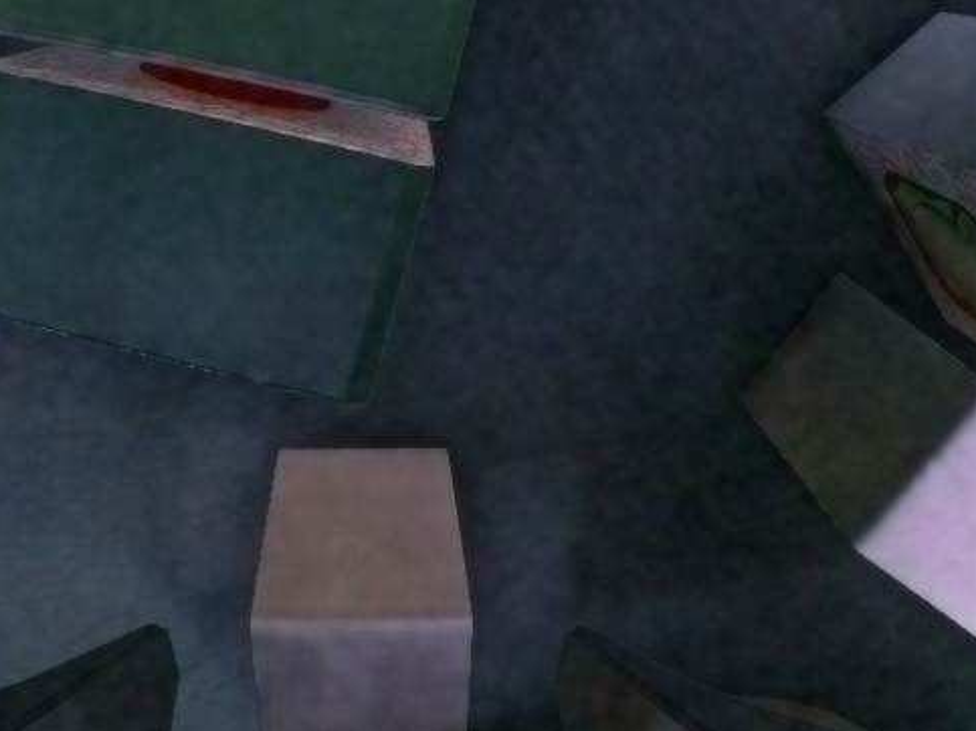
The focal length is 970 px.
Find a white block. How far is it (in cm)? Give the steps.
Pixel: (338, 620)
Endpoints: (251, 651), (470, 651)
Size in the image = 470 - 251 = 219 px
Actual size ≈ 2.1 cm
Depth = focal length · actual size / size in the image = 970 · 2.1 / 219 = 9.3 cm
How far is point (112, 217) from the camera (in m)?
0.074
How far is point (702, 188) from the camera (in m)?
0.112
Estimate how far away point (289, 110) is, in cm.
8.2
